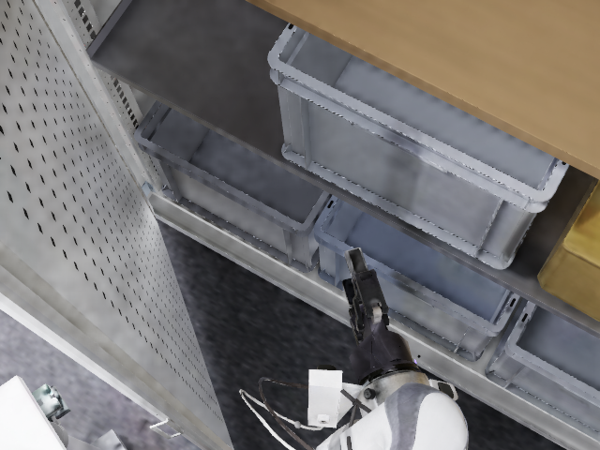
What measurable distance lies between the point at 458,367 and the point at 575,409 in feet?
0.873

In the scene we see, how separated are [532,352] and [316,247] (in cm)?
51.4

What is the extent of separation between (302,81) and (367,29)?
0.638 ft

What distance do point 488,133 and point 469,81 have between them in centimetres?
52.5

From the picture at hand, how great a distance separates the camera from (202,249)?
229.1 cm

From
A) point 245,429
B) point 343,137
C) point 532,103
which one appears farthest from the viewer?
point 245,429

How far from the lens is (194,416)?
5.017ft

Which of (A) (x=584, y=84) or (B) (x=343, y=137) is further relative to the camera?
(B) (x=343, y=137)

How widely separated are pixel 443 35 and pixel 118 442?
4.363 ft

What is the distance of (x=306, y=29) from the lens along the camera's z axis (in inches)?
43.28

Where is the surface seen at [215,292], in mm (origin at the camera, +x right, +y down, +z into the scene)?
(-193, 152, 2258)

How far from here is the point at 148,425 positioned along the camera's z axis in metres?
2.170

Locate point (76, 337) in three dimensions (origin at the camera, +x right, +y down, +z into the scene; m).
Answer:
(-0.200, 0.101, 0.887)

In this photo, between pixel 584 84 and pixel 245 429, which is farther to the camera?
pixel 245 429

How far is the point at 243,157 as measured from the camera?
227.3 cm

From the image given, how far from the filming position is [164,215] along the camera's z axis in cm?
227.1

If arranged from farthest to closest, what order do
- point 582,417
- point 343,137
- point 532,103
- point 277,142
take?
point 582,417 → point 277,142 → point 343,137 → point 532,103

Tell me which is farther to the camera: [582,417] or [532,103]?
[582,417]

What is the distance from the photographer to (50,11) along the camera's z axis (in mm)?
1495

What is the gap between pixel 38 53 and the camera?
47.18 inches

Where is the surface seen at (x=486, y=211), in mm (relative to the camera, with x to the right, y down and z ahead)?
(254, -19, 1354)

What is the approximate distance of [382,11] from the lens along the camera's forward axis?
108.1 cm

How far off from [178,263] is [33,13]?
1056 mm
